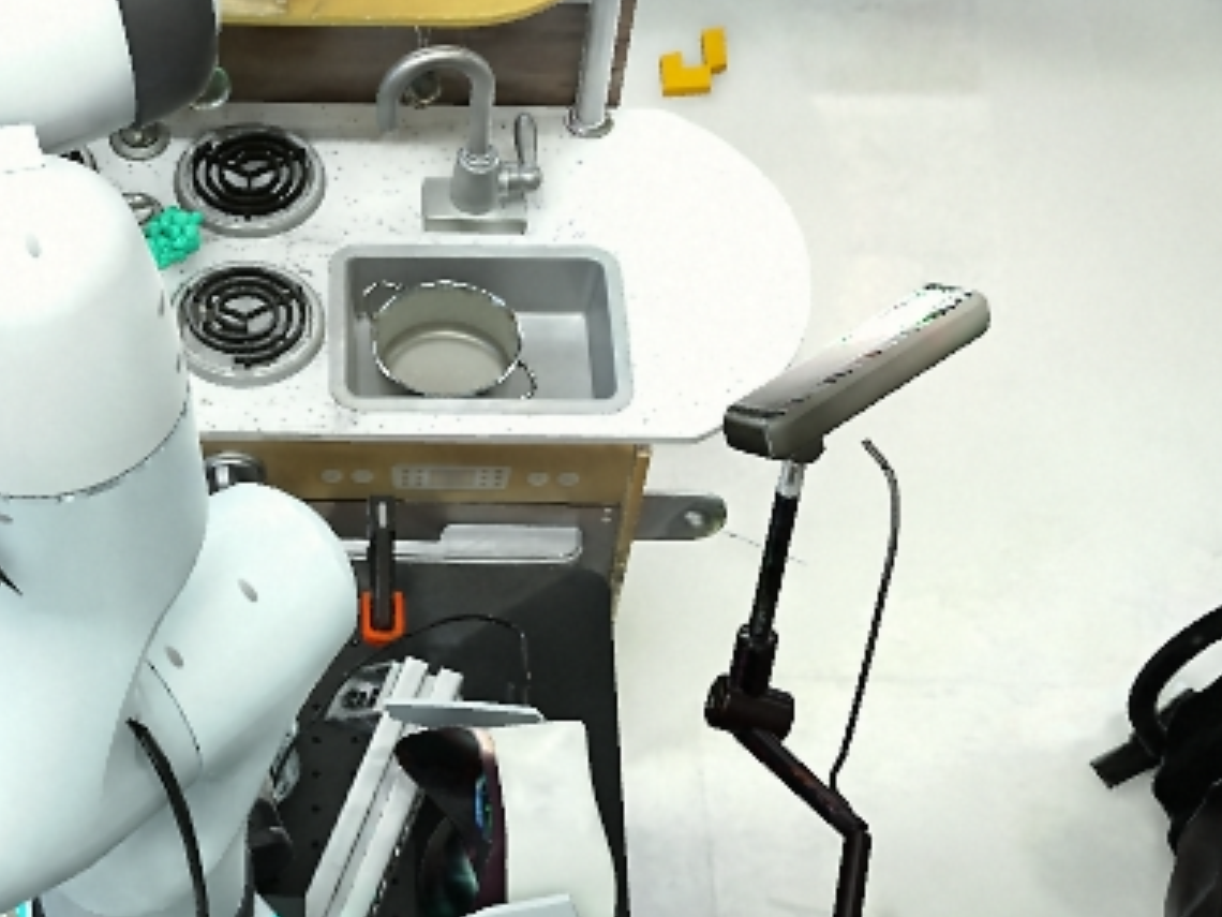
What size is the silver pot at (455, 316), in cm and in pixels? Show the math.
Physical size ≈ 13.2 cm
Opposite edges: (370, 339), (524, 339)
Size in the image = 524 - 370 = 154 px
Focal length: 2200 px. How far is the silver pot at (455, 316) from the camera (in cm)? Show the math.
Distance from the camera = focal length · physical size / size in the image = 2200 · 13.2 / 154 = 188.6 cm
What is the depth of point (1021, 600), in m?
2.399
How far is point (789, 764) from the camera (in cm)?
128.9
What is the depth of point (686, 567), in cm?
240.9
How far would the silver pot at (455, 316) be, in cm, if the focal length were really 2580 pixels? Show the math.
Distance from the camera = focal length · physical size / size in the image = 2580 · 13.2 / 154 = 221.1 cm
